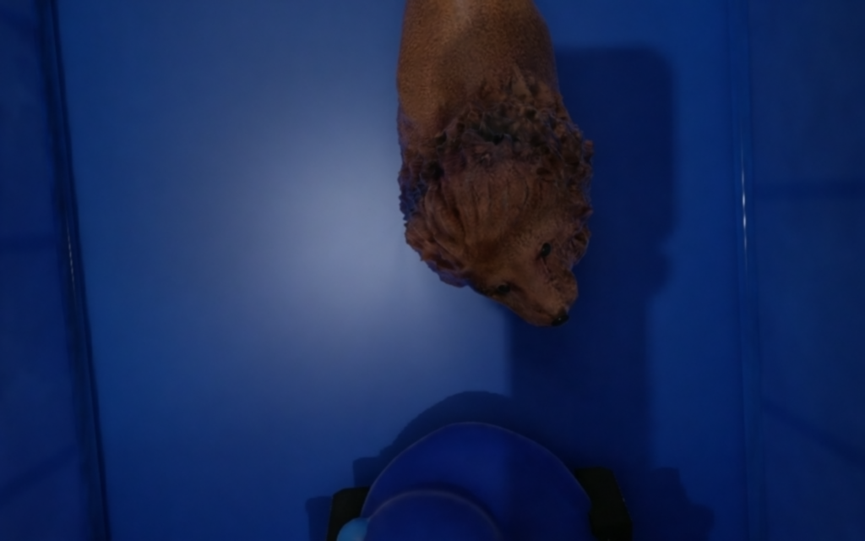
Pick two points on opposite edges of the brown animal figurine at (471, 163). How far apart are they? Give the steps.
Physical size ≈ 3.2 cm
Opposite edges: (402, 163), (592, 163)
Size in pixels = 592 - 402 = 190 px
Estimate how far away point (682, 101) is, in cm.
18.8
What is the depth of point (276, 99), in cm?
18.9
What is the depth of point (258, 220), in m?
0.19
